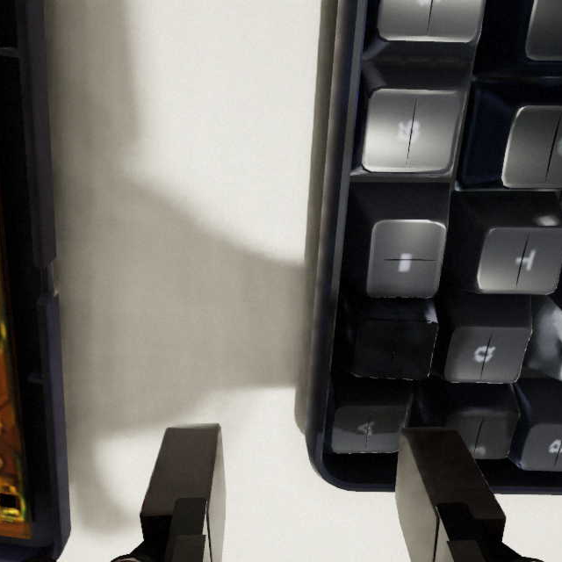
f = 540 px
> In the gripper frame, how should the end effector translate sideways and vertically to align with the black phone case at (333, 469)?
right 0.7 centimetres, down 1.9 centimetres
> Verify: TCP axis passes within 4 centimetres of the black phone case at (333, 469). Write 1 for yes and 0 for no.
1
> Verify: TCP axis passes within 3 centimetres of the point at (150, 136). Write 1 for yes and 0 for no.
0
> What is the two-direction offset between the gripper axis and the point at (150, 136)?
left 2.7 centimetres, up 4.8 centimetres
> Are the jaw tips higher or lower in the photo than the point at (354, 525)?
higher
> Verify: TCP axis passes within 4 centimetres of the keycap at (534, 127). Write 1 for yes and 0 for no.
0
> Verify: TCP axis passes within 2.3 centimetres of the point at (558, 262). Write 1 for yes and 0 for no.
0
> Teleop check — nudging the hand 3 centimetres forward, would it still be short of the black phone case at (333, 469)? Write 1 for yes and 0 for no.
0
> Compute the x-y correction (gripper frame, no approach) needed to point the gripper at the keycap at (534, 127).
right 3.2 centimetres, up 5.1 centimetres
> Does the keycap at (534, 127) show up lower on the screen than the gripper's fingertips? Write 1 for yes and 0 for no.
0
